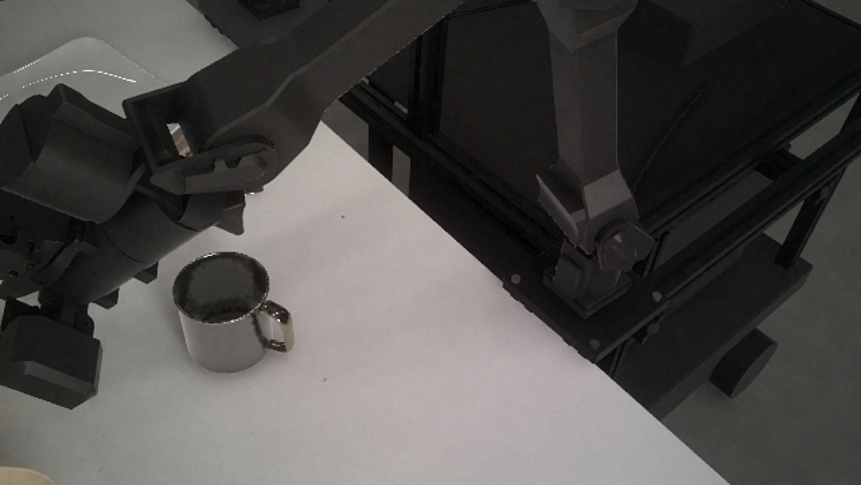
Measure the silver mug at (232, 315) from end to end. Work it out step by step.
Actual size ~ 10.9 cm
Endpoints: (208, 254), (253, 366)
Apparent size = sqrt((253 - 208)**2 + (366 - 254)**2) = 121 px
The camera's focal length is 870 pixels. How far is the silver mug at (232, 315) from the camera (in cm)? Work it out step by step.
Depth = focal length * actual size / apparent size = 870 * 10.9 / 121 = 78.4 cm
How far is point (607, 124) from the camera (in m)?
0.674
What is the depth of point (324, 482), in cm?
72.2
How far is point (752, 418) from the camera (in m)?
1.687
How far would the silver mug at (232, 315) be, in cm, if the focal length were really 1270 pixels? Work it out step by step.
Depth = focal length * actual size / apparent size = 1270 * 10.9 / 121 = 114.4 cm
